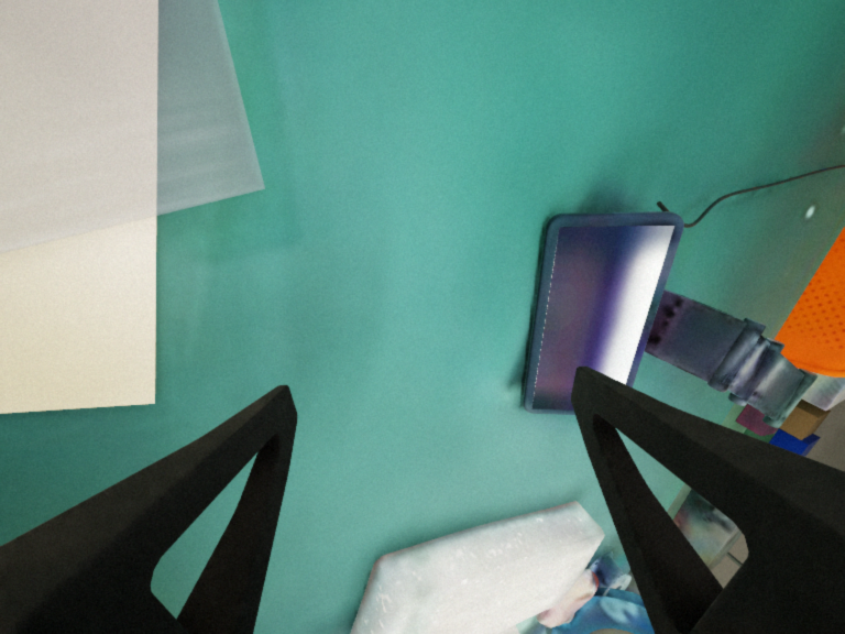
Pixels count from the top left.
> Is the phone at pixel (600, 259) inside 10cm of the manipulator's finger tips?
No
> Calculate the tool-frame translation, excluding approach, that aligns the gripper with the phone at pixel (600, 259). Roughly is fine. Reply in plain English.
The gripper should go 12cm right and 1cm down.
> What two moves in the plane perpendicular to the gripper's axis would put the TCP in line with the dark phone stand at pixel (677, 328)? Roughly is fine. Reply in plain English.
Shift 18cm right and 6cm down.
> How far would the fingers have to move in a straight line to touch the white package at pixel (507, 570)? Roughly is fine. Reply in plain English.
About 34cm from the white package at pixel (507, 570).
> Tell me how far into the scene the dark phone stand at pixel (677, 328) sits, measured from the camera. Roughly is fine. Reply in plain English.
Looks like 26cm.
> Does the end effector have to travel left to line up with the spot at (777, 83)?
No
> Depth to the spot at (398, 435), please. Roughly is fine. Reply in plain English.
About 26cm from the camera.
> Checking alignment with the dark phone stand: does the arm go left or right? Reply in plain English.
right
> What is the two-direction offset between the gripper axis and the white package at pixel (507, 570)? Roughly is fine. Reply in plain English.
Move the gripper 8cm right and 32cm down.
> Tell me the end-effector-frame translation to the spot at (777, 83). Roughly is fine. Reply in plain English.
It's 28cm right, 9cm up and 24cm forward in the gripper's frame.
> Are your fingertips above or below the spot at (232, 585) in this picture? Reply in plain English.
In the picture, the fingertips are above the spot at (232, 585).
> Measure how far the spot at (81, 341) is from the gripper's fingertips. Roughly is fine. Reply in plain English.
14cm away.
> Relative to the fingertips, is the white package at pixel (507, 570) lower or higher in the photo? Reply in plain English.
The white package at pixel (507, 570) is lower in the photo.
